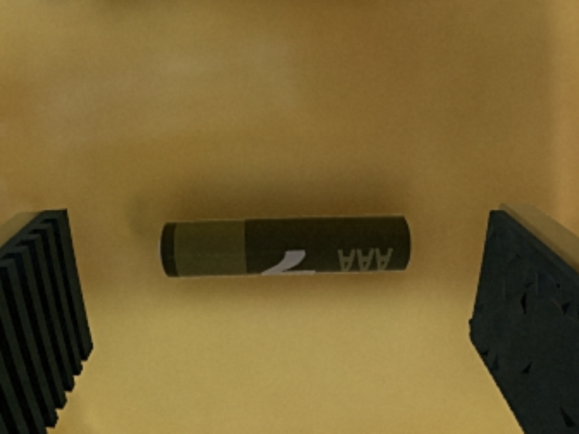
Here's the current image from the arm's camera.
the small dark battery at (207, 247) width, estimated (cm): 1.0
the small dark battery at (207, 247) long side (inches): 1.7
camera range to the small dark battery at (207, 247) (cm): 8.6
